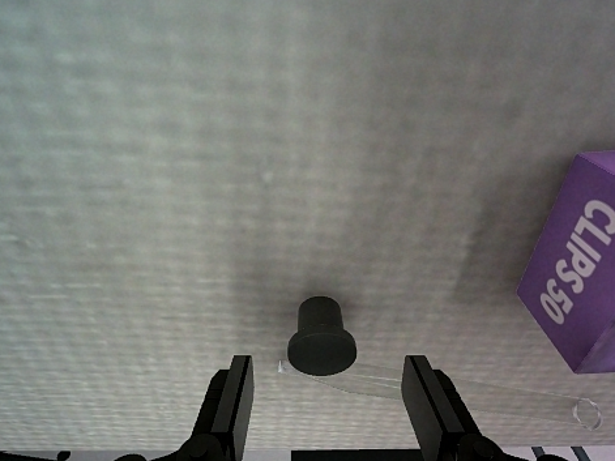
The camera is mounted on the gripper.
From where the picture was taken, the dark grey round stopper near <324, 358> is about 15cm away.
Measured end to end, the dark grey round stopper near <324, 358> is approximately 4cm.
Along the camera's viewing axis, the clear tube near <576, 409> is 21cm out.
